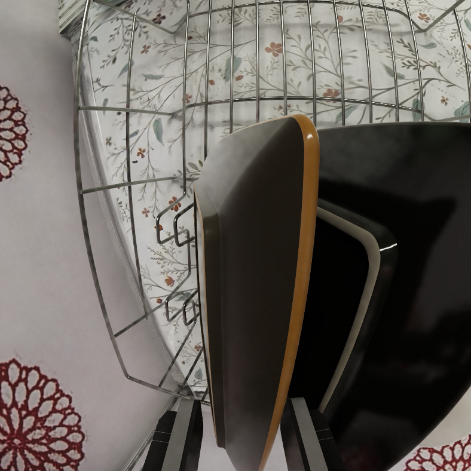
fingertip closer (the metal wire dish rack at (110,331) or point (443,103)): The metal wire dish rack
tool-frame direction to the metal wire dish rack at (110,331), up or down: Down
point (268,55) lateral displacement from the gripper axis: 31 millimeters to the right
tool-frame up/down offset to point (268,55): 230 millimeters up
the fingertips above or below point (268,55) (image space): Below
